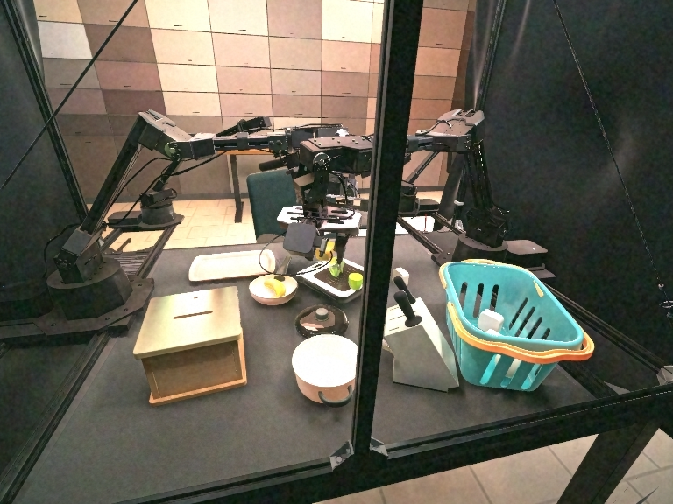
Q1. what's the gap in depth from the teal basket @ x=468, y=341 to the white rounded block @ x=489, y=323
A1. 18.6 cm

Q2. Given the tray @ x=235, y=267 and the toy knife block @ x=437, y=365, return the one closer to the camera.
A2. the toy knife block

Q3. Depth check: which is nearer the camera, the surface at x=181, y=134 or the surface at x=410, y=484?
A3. the surface at x=181, y=134

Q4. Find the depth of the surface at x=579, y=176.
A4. 81.8 cm

